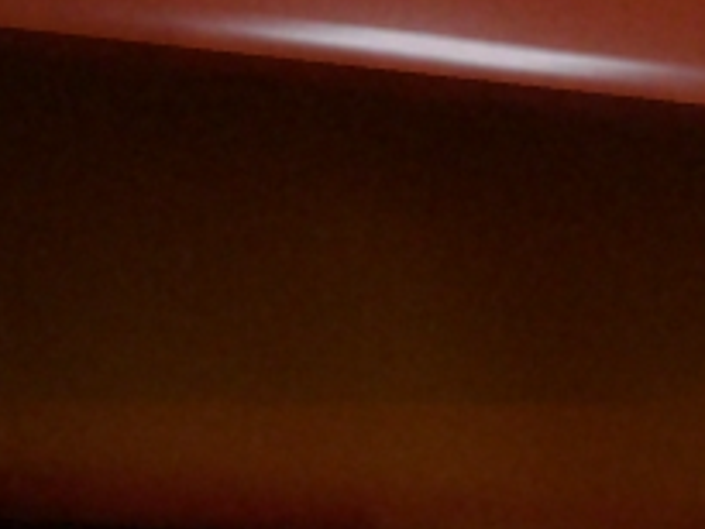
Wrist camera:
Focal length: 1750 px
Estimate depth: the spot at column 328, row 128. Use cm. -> ~12.0cm
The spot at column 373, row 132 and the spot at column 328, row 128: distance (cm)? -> ~0.3cm
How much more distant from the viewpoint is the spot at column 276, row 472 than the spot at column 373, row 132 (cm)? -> ~8.7cm
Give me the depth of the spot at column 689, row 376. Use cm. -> ~17.1cm
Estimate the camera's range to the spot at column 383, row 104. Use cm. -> ~11.7cm
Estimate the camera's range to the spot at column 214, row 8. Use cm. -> ~11.3cm
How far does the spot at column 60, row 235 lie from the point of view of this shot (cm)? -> ~13.9cm
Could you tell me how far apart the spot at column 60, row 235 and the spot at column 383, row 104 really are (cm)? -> ~3.5cm
